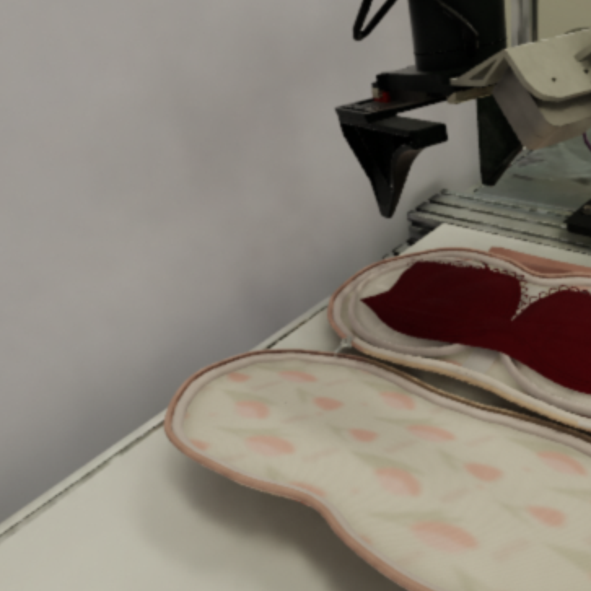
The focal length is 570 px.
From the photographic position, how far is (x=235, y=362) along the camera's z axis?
48.9 cm

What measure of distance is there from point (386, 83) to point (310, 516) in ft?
0.949

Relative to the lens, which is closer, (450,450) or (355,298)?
(450,450)

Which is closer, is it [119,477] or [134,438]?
[119,477]

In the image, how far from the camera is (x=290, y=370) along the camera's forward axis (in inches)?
19.39

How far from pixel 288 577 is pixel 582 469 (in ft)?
0.631

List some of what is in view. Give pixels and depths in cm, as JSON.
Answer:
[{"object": "tulip print case", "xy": [337, 420], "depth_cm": 41.5}]

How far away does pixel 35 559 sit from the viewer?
40.8cm

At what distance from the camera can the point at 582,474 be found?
1.185 feet

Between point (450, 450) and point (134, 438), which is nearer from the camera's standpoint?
point (450, 450)

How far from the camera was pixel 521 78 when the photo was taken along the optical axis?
0.254 m

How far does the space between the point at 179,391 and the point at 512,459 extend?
0.233 metres

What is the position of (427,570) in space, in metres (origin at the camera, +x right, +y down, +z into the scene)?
(0.062, 0.127, 0.281)

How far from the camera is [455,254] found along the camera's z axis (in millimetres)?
612

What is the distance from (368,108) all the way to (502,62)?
0.336 ft

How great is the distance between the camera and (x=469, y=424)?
419mm

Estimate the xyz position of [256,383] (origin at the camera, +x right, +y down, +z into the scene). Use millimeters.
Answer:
(-30, 68, 466)

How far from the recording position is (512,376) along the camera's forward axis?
17.46 inches
